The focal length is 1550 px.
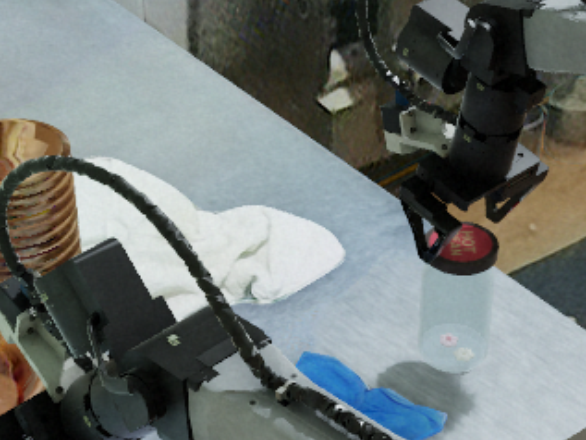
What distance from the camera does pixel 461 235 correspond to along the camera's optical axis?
1.479m

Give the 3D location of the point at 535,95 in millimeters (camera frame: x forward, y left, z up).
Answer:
(1308, -204, 105)

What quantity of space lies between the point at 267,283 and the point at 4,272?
31.2cm

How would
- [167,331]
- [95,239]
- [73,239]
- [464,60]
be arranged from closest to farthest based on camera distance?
1. [167,331]
2. [464,60]
3. [73,239]
4. [95,239]

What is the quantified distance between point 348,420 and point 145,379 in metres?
0.143

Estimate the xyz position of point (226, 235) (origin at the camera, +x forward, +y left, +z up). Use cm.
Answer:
(167.1, 7.2, -1.7)

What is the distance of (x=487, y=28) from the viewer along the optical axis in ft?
4.127

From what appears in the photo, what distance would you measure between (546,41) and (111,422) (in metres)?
0.474

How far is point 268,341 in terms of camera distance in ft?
3.104

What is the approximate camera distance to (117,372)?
98.7 cm

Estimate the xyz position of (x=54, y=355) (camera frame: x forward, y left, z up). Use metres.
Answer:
(1.099, 0.169, -0.096)

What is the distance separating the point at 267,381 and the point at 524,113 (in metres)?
0.509

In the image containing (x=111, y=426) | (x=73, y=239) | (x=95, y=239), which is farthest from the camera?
(x=95, y=239)

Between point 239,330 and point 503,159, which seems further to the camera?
point 503,159

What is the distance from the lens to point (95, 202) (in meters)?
1.733

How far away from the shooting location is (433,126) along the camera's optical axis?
1426 mm

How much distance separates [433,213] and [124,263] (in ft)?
1.441

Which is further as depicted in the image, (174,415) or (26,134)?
(26,134)

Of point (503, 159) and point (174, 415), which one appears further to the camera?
point (503, 159)

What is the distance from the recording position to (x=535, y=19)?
1.236 metres

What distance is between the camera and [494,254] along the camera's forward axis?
4.777 feet

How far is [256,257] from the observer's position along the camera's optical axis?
5.399 ft

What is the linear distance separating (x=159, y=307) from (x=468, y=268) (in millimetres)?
502
